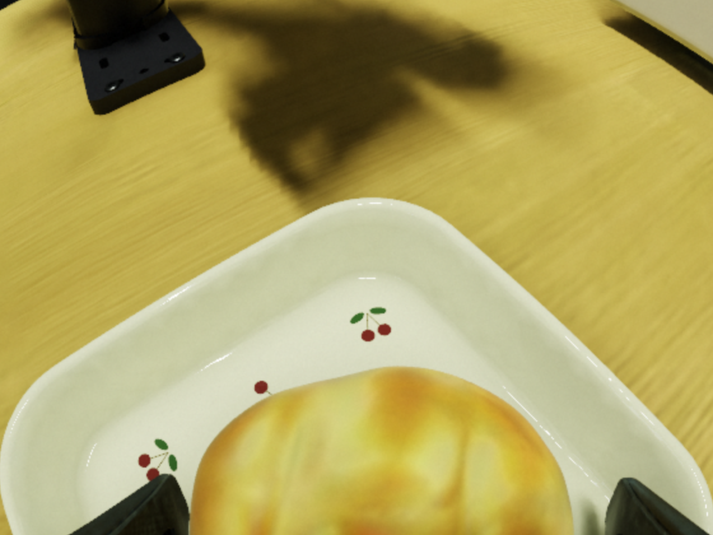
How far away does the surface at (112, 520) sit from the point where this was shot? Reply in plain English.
The camera is 0.076 m from the surface at (112, 520).
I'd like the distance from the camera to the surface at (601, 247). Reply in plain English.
Approximately 0.165 m.
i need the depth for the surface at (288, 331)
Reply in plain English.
It's 0.149 m away.
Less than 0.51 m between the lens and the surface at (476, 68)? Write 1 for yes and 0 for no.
1
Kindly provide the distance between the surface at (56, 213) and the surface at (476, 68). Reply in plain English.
Roughly 0.219 m in a straight line.
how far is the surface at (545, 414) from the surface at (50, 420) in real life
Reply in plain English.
roughly 0.142 m
